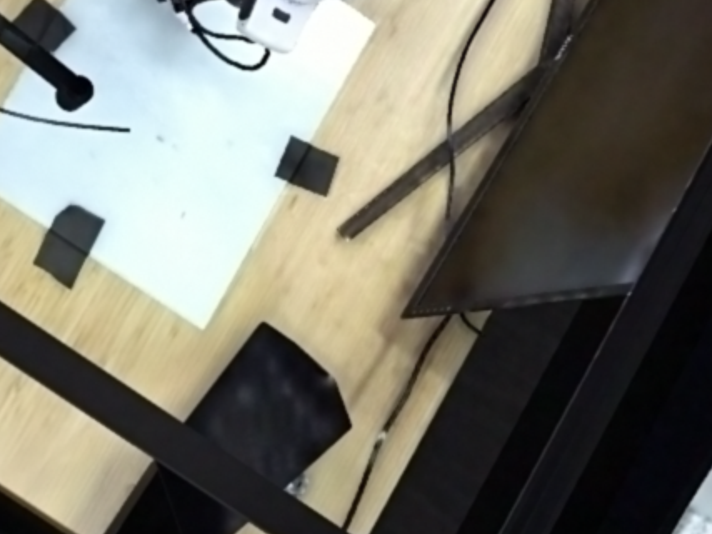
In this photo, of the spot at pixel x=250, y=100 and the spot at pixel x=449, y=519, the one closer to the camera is the spot at pixel x=250, y=100.
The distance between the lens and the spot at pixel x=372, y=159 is 14.9 feet.
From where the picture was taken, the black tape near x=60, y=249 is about 14.4 feet away.
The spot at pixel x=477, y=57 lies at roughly 15.1 feet from the camera.
